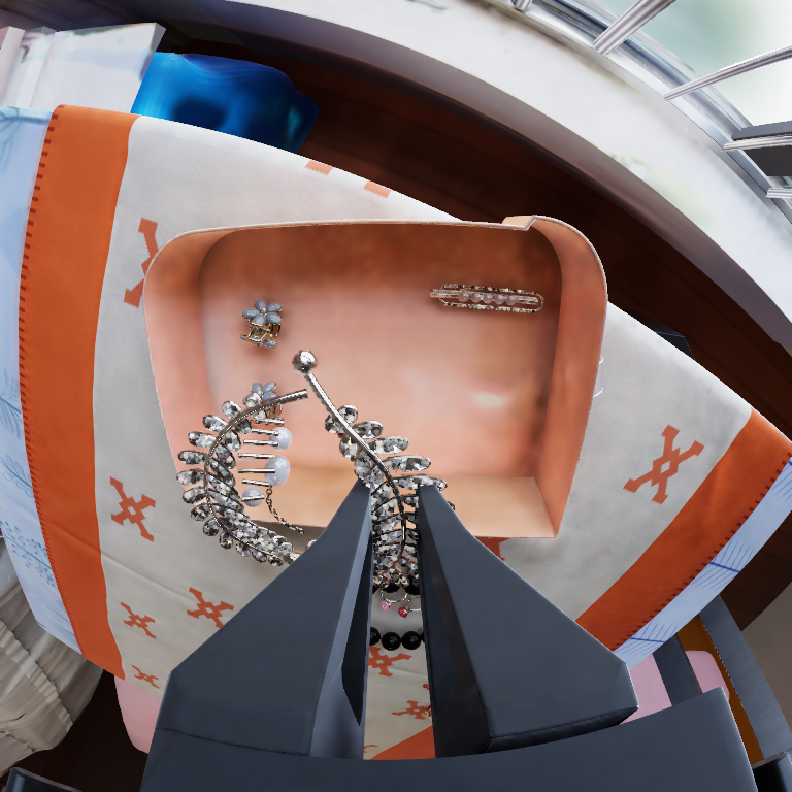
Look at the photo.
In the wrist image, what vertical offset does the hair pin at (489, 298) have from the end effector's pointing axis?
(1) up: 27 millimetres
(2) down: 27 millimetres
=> 1
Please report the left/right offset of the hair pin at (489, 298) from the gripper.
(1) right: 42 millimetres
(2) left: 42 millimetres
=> 1
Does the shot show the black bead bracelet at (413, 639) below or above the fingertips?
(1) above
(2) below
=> 2
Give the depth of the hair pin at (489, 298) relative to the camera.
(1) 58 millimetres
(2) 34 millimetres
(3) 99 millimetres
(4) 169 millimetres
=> 4
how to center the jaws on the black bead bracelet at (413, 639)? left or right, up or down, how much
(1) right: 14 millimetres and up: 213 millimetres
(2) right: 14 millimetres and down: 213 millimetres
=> 2
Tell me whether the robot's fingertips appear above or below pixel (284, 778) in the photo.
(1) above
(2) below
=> 1
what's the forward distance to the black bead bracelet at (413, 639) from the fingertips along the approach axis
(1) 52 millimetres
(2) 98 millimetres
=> 1
